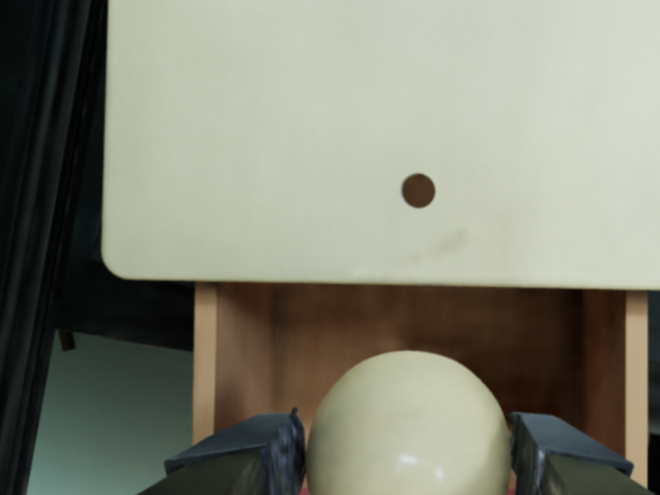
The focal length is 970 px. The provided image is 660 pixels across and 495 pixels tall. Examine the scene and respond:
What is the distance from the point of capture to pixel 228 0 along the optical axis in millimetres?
229

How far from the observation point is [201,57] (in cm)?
23.0

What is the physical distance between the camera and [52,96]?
13.29 inches

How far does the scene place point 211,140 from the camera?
0.231 meters

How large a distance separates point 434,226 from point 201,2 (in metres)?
0.076

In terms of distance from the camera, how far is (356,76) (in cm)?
22.6

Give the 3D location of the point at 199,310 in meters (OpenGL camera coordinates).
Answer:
(-0.032, -0.015, -0.247)

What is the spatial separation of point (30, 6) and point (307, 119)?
0.169m

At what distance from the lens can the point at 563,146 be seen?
22.0 centimetres

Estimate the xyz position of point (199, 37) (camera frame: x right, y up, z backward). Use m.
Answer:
(-0.031, 0.050, -0.230)

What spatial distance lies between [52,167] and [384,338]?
0.124 meters

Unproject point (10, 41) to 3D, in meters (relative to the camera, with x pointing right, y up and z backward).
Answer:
(-0.113, 0.074, -0.353)

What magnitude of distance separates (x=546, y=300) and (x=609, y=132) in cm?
10.7

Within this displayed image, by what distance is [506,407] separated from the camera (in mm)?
319

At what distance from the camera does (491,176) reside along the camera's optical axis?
0.731 feet

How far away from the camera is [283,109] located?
0.749 feet
